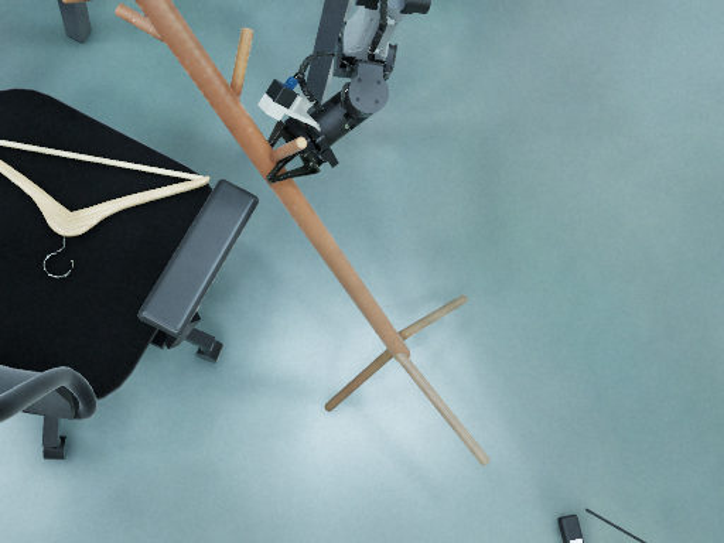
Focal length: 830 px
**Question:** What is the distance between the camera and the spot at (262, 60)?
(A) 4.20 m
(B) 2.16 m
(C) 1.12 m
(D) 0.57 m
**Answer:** B

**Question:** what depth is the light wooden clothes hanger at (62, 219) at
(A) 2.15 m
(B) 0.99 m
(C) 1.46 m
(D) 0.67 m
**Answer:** C

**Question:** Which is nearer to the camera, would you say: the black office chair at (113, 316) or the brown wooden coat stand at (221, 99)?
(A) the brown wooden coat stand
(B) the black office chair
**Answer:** A

